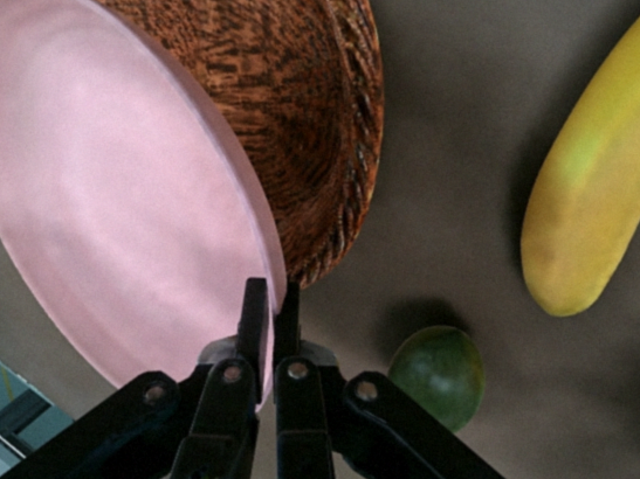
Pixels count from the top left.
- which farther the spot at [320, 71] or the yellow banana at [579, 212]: the spot at [320, 71]
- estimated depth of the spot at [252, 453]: 115 millimetres
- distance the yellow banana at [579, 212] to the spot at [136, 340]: 236 millimetres
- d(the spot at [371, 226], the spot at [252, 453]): 188 millimetres
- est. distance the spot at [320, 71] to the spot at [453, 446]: 195 millimetres
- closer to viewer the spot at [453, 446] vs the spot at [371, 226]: the spot at [453, 446]
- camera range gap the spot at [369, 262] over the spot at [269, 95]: 50 millimetres
